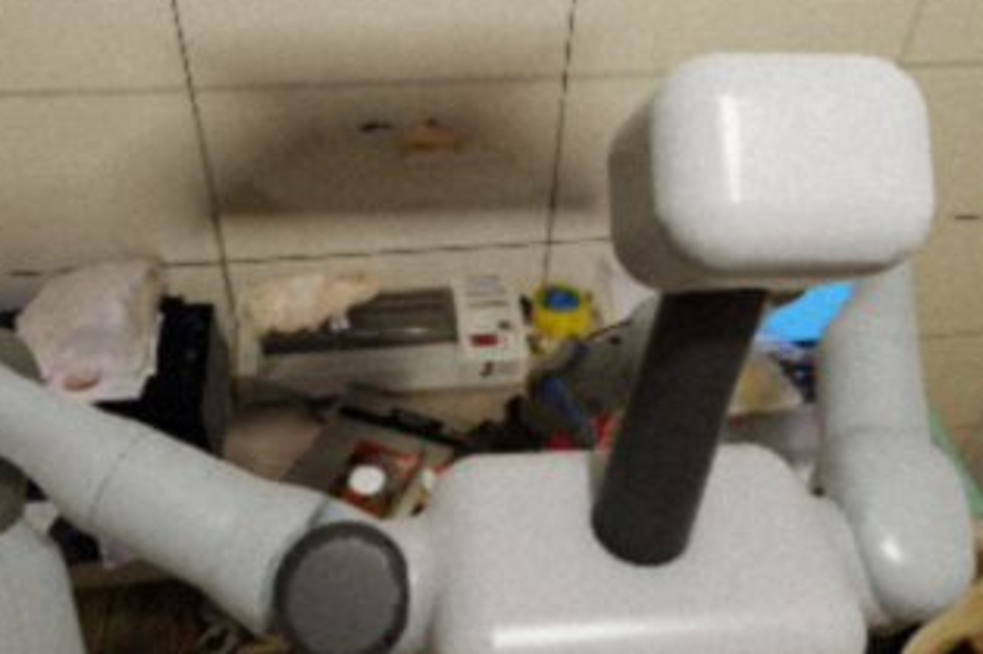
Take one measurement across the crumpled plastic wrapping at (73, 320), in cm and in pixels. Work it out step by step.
Physical size ≈ 22.6 cm
Edges: (15, 320), (156, 320)
Apparent size = 156 - 15 = 141 px
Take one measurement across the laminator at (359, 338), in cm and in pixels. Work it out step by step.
Physical size ≈ 50.0 cm
Edges: (238, 345), (525, 330)
Apparent size = sqrt((525 - 238)^2 + (345 - 330)^2) = 287 px
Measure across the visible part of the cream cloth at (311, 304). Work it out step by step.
Physical size ≈ 20.4 cm
Edges: (260, 313), (375, 295)
Apparent size = sqrt((375 - 260)^2 + (313 - 295)^2) = 116 px
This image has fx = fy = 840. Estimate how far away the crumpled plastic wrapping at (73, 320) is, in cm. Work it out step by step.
Depth = focal length * physical size / apparent size = 840 * 22.6 / 141 = 134.6 cm
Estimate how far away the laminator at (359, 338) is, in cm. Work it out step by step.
Depth = focal length * physical size / apparent size = 840 * 50.0 / 287 = 146.3 cm
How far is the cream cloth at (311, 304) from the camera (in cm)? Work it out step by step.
Depth = focal length * physical size / apparent size = 840 * 20.4 / 116 = 147.7 cm
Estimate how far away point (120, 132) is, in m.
1.343
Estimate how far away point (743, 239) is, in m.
0.405
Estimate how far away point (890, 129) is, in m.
0.410
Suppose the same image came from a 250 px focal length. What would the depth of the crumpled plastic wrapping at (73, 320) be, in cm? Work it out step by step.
Depth = focal length * physical size / apparent size = 250 * 22.6 / 141 = 40.1 cm
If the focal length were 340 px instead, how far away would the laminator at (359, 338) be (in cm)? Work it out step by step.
Depth = focal length * physical size / apparent size = 340 * 50.0 / 287 = 59.2 cm
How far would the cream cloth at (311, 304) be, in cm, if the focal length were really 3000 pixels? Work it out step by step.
Depth = focal length * physical size / apparent size = 3000 * 20.4 / 116 = 527.6 cm
